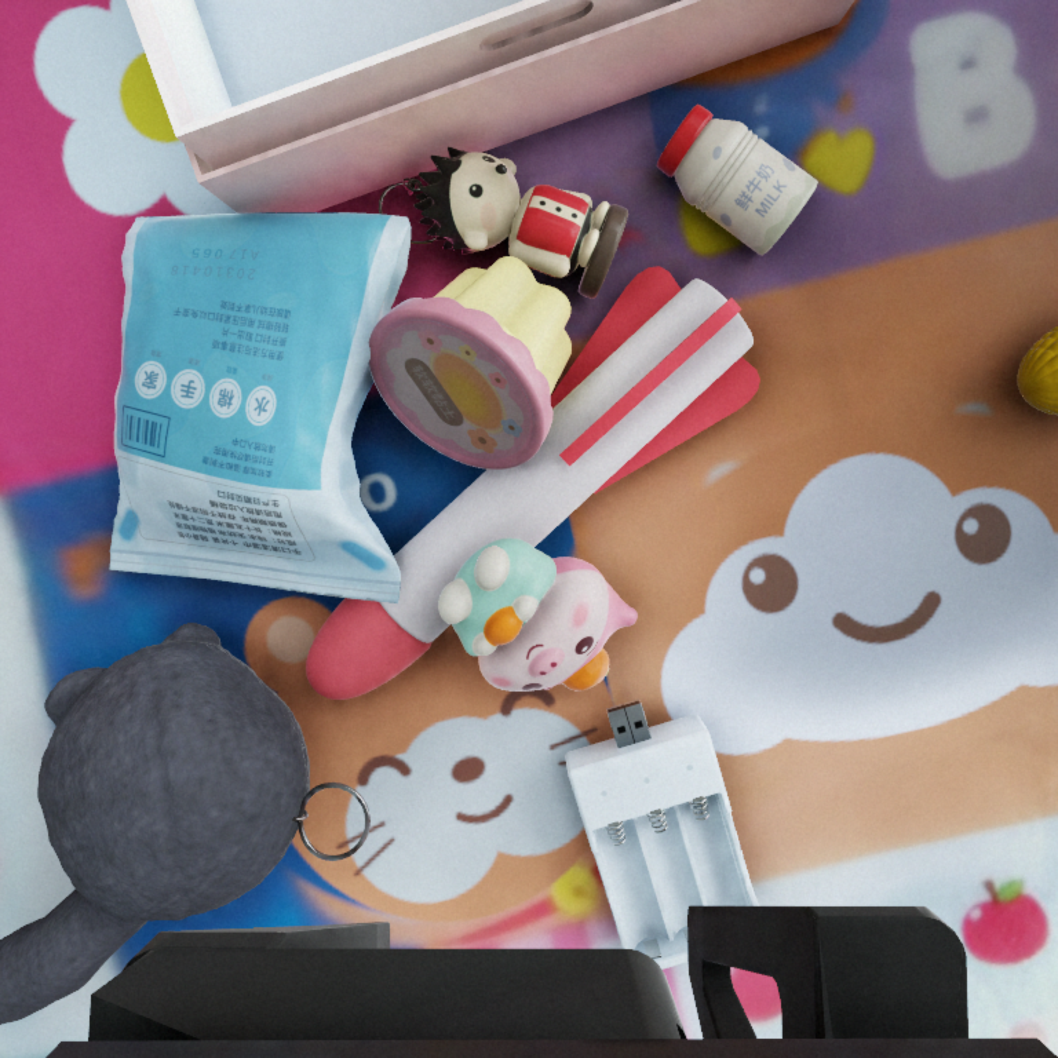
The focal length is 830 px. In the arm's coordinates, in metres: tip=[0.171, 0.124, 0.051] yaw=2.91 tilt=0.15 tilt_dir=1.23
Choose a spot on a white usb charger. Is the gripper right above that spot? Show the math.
White usb charger: at (667, 794)
Going straight down, the gripper lands at: (540, 755)
Gap right in the picture ≈ 0.041 m
Gap up in the picture ≈ -0.005 m
Picture right, in the arm's axes = (cos(yaw), sin(yaw)) = (cos(2.91), sin(2.91)) = (-0.973, 0.230)
Picture up, in the arm's axes = (-sin(yaw), cos(yaw)) = (-0.230, -0.973)
Move = gap right · picture right + gap up · picture up = 0.041 · (-0.973, 0.230) + (-0.005) · (-0.230, -0.973) = (-0.039, 0.014) m
Target = tip + move = (0.171, 0.124) + (-0.039, 0.014) = (0.132, 0.138) m
Length of the move = √((-0.039)² + 0.014²) = 0.041 m
Lined up (within 0.02 m)? 0.041 ≥ 0.02, so no
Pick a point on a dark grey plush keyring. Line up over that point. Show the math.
Dark grey plush keyring: at (139, 784)
Going straight down, the gripper lands at: (540, 755)
Gap right in the picture ≈ -0.106 m
Gap up in the picture ≈ 0.019 m (measured in the arm's xy plane; from this camera angle, the point appears below the landing spot)
Picture right, in the arm's axes = (cos(yaw), sin(yaw)) = (cos(2.91), sin(2.91)) = (-0.973, 0.230)
Picture up, in the arm's axes = (-sin(yaw), cos(yaw)) = (-0.230, -0.973)
Move = gap right · picture right + gap up · picture up = -0.106 · (-0.973, 0.230) + 0.019 · (-0.230, -0.973) = (0.099, -0.043) m
Target = tip + move = (0.171, 0.124) + (0.099, -0.043) = (0.270, 0.081) m
Length of the move = √(0.099² + (-0.043)²) = 0.108 m
Already lined up (within 0.02 m)? 0.108 ≥ 0.02, so no
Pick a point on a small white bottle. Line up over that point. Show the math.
Small white bottle: at (737, 172)
Going straight down, the gripper lands at: (540, 755)
Gap right in the picture ≈ 0.058 m
Gap up in the picture ≈ 0.188 m
Picture right, in the arm's axes = (cos(yaw), sin(yaw)) = (cos(2.91), sin(2.91)) = (-0.973, 0.230)
Picture up, in the arm's axes = (-sin(yaw), cos(yaw)) = (-0.230, -0.973)
Move = gap right · picture right + gap up · picture up = 0.058 · (-0.973, 0.230) + 0.188 · (-0.230, -0.973) = (-0.100, -0.170) m
Target = tip + move = (0.171, 0.124) + (-0.100, -0.170) = (0.071, -0.046) m
Length of the move = √((-0.100)² + (-0.170)²) = 0.197 m
Already lined up (within 0.02 m)? 0.197 ≥ 0.02, so no
